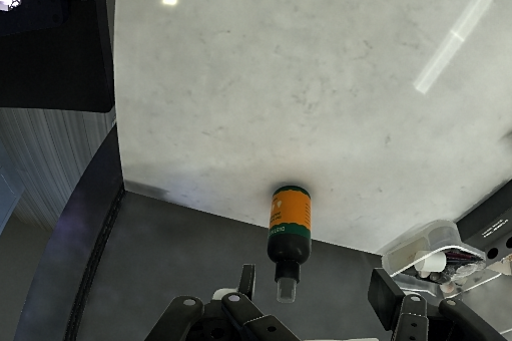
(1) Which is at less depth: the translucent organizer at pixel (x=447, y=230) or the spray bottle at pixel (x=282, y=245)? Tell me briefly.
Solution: The spray bottle sits closer.
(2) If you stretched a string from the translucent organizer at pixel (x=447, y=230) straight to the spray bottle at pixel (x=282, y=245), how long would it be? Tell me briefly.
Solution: It's about 239 mm.
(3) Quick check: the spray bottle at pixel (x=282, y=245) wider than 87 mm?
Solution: no
